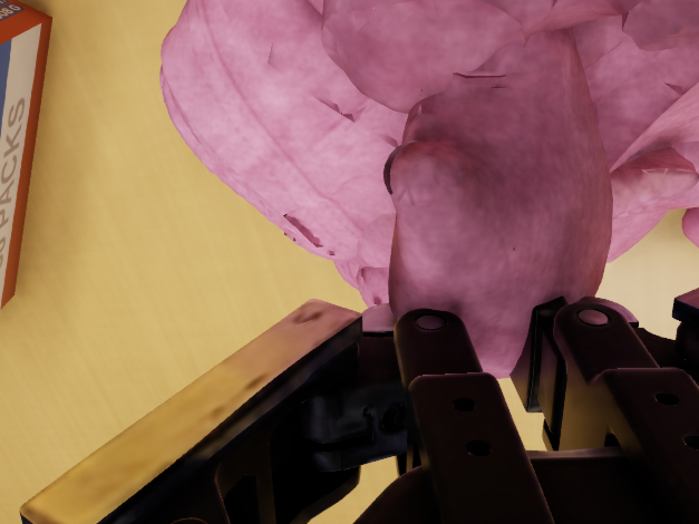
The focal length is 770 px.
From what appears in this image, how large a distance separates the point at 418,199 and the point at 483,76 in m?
0.030

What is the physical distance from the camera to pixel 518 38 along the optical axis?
5.18 inches

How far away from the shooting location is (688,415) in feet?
0.320

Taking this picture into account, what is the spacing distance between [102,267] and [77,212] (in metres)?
0.030

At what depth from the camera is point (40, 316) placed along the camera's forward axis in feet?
1.279

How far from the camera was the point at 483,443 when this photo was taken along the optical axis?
93 mm

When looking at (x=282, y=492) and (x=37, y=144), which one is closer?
(x=282, y=492)

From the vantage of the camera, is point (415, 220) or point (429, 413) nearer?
point (429, 413)

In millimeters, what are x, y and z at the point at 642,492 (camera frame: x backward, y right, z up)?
(-94, 35, -28)

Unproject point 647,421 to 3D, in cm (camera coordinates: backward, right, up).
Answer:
(-9.6, 3.7, -2.0)

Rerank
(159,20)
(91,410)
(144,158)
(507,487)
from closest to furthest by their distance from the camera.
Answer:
1. (507,487)
2. (159,20)
3. (144,158)
4. (91,410)

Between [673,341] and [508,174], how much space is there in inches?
1.58

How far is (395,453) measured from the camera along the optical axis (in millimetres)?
130

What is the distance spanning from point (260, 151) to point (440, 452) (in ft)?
0.408

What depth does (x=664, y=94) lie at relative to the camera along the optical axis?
188 mm

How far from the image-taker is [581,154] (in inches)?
5.58

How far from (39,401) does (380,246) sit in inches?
11.54

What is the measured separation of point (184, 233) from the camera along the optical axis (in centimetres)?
34.2

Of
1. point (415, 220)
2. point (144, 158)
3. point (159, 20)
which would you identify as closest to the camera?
point (415, 220)

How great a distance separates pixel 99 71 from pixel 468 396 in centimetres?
25.4

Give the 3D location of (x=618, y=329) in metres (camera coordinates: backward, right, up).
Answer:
(-0.126, 0.043, -0.011)

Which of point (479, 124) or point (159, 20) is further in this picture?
point (159, 20)

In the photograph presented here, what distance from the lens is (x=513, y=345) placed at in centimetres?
14.4
